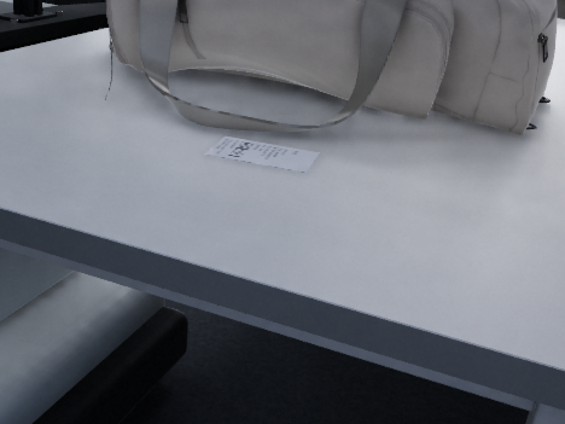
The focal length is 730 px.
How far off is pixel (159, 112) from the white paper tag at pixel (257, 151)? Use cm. A string stretched from the white paper tag at pixel (257, 151) to pixel (159, 112) would measure 13.7 centimetres.
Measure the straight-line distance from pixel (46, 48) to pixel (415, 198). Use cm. The actual distance between pixel (46, 48) and pixel (415, 198) is close to 56.2 centimetres.
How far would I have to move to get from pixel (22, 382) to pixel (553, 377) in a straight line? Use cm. The real-world distance between pixel (22, 382) and pixel (553, 377) is approximately 93.9 centimetres.
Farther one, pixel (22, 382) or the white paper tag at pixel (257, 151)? Of the two, pixel (22, 382) and the white paper tag at pixel (257, 151), the farther is pixel (22, 382).
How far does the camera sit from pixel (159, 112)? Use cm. The picture puts pixel (159, 112) at a depth of 72.3 centimetres.
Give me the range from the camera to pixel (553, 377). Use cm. The range from the camera to pixel (553, 377) is 38.8 centimetres.
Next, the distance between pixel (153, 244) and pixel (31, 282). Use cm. The Euclidean distance from pixel (153, 244) to pixel (31, 282) measures 90.3 centimetres.
